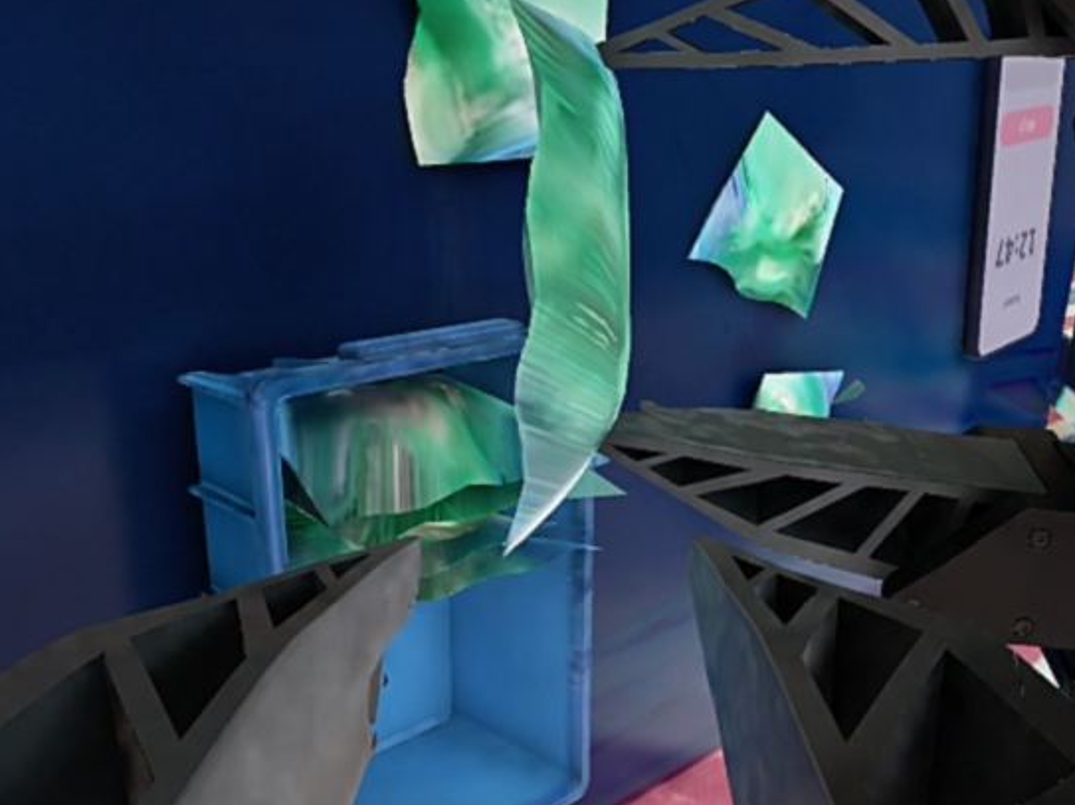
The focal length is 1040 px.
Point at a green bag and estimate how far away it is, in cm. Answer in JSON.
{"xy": [573, 214], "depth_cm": 14.3}
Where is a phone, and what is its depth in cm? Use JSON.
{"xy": [994, 299], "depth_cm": 52.1}
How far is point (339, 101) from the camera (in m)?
0.263
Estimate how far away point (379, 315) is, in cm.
28.4
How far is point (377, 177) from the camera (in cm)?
27.5
